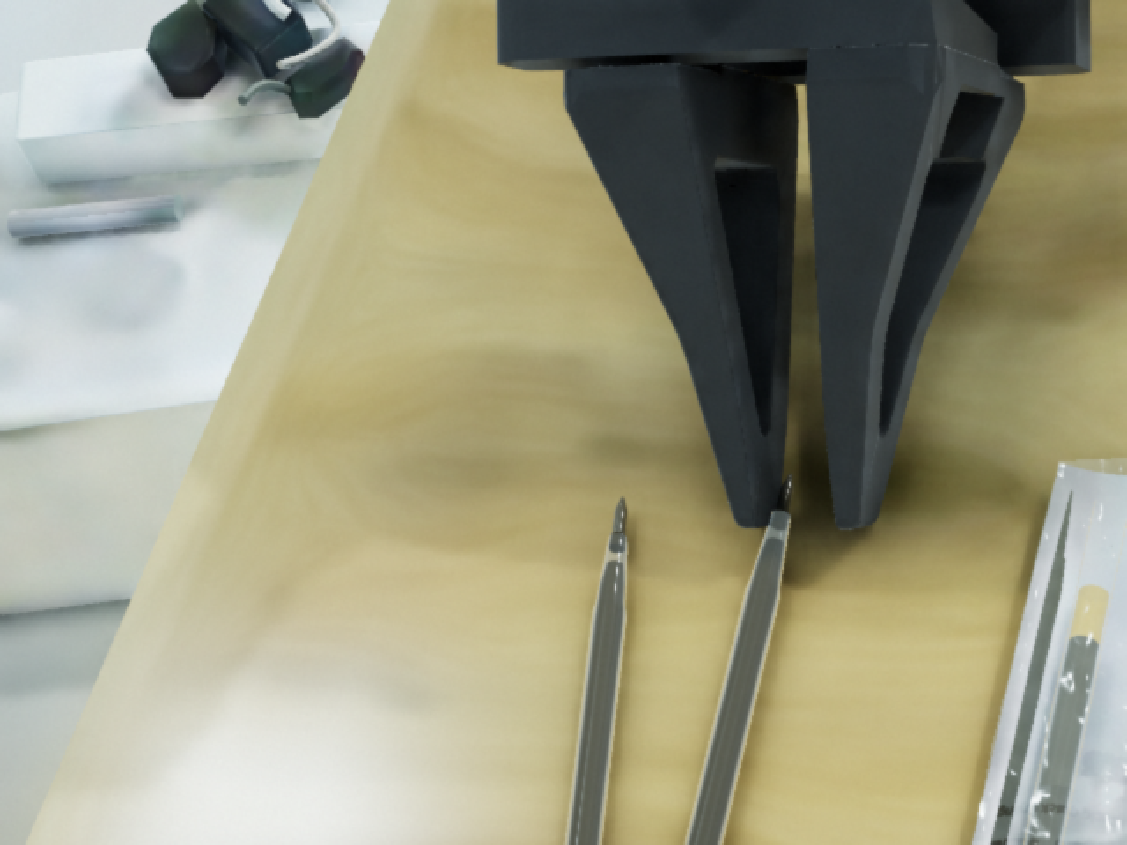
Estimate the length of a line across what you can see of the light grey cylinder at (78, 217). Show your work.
Actual span: about 8.3 cm
Edges: (7, 224), (184, 207)
Span in the image = sqrt((184 - 7)^2 + (224 - 207)^2) = 178 px
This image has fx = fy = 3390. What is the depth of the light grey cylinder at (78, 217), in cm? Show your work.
Distance from the camera = focal length * actual span / span in the image = 3390 * 8.3 / 178 = 158.1 cm
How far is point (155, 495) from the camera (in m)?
1.47
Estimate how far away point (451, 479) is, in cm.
58.3
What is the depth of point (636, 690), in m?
0.54
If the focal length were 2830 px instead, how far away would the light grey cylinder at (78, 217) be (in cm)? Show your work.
Distance from the camera = focal length * actual span / span in the image = 2830 * 8.3 / 178 = 132.0 cm
